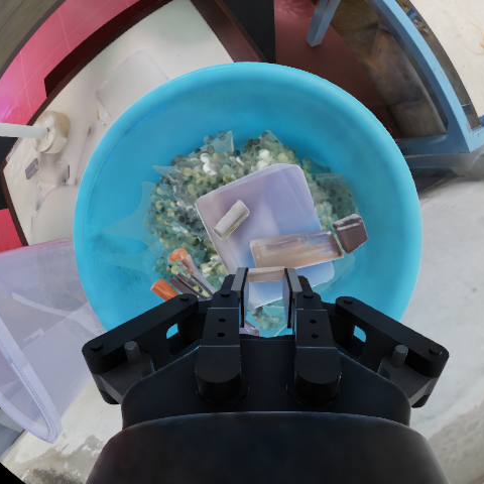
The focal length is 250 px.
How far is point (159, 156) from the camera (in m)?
0.188
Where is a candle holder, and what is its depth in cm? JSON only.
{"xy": [49, 123], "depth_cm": 20.7}
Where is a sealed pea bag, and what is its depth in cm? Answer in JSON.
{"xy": [187, 175], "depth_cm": 18.5}
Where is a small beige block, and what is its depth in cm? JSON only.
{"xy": [261, 277], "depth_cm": 15.6}
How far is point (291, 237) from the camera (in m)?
0.161
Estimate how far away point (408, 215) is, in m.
0.134
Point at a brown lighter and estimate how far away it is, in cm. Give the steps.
Pixel: (263, 249)
Opposite edges: (253, 257), (338, 244)
Size in pixels = √((338 - 253)² + (257 - 244)²) = 86 px
Real size ≈ 5.7 cm
Distance from the camera = focal length · real size / size in pixels = 250 · 5.7 / 86 = 16.6 cm
